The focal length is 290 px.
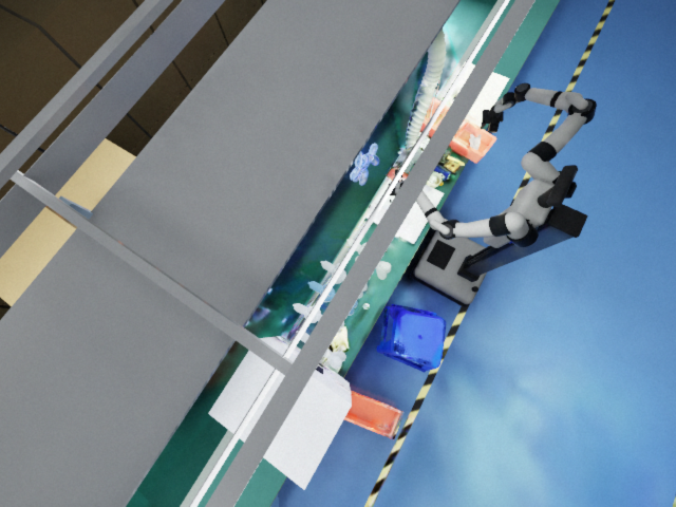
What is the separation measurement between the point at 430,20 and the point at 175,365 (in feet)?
4.72

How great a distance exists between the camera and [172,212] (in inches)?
35.62

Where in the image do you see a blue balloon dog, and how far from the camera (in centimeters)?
(362, 158), 159.1 centimeters

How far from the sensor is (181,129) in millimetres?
986

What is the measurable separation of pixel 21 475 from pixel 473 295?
2.39 m

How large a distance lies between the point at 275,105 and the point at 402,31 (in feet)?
1.78

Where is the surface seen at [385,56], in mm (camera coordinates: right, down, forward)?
(163, -701, 1039)

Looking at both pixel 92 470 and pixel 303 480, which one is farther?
pixel 303 480

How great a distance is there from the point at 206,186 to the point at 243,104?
1.096 feet

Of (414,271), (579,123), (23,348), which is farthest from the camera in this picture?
(414,271)

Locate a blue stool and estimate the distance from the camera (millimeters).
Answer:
[414,344], 1882 millimeters

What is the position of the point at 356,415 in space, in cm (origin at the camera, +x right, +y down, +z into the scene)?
(13.1, 121.9, 218.1)

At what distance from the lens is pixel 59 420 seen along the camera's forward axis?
753 millimetres

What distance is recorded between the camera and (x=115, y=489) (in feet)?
2.33

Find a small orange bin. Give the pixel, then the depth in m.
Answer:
[387,427], 2.161 m

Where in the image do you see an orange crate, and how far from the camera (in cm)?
(461, 144), 178.3 cm

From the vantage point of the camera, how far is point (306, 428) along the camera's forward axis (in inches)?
41.83

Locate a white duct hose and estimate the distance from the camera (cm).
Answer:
(426, 98), 166.3 cm

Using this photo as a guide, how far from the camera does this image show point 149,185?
933 millimetres

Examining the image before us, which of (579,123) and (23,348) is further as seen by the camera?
(579,123)

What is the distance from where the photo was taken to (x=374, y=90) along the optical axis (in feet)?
3.29

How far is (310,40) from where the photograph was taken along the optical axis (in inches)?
42.08
